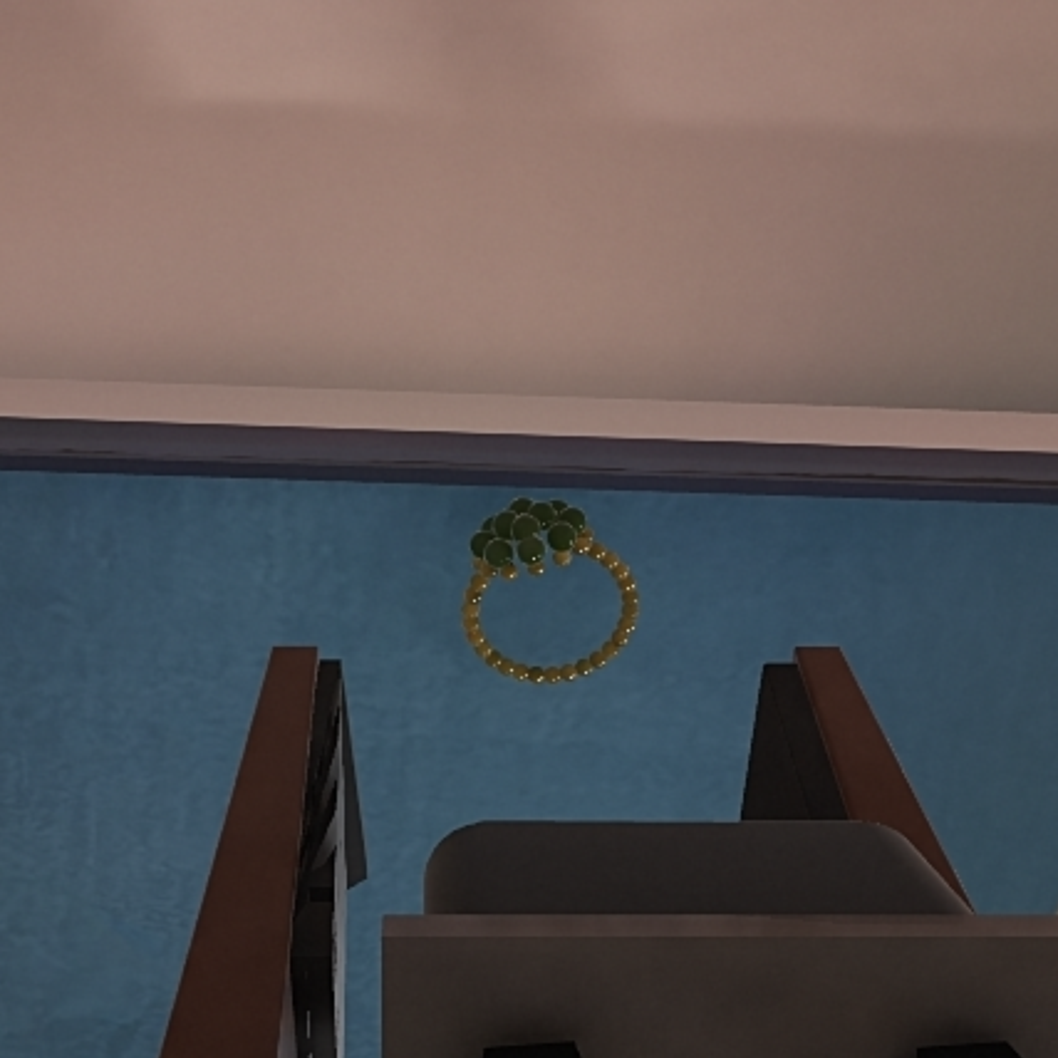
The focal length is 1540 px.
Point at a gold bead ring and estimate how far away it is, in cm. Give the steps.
Position in the image: (571, 529)
Endpoints: (466, 590), (636, 590)
Size in pixels = 636 - 466 = 170 px
Actual size ≈ 2.0 cm
Depth = focal length * actual size / size in pixels = 1540 * 2.0 / 170 = 18.1 cm
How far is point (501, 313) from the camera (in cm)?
17.4
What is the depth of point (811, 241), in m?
0.171
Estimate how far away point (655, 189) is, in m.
0.169
